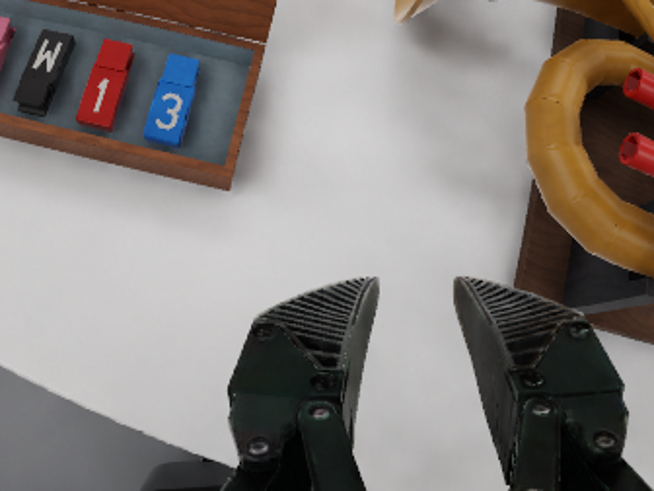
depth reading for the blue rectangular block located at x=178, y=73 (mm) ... 296
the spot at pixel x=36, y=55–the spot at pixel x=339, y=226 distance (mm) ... 192
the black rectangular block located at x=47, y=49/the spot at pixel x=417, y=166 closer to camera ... black rectangular block located at x=47, y=49
